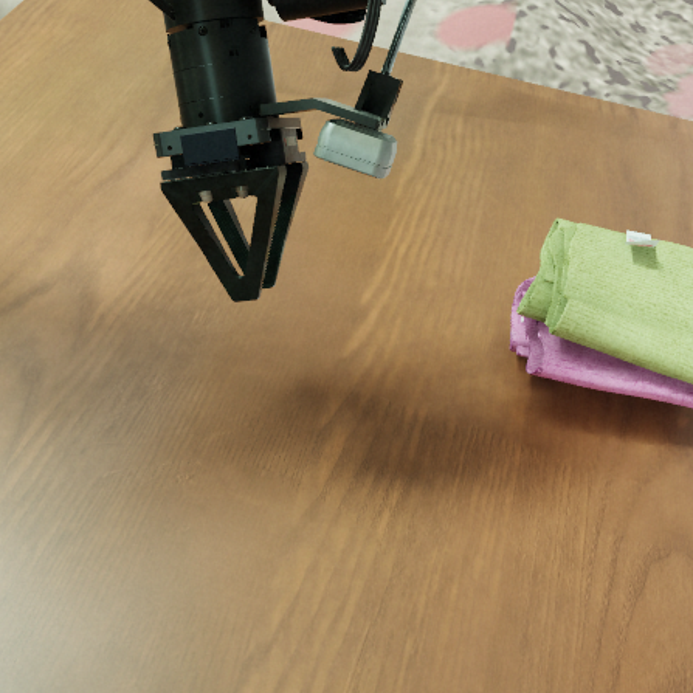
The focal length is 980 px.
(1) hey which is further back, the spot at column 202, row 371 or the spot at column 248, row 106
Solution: The spot at column 202, row 371.
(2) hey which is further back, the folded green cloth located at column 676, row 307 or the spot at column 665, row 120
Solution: The spot at column 665, row 120.
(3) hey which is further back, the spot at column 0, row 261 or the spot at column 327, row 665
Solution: The spot at column 0, row 261.
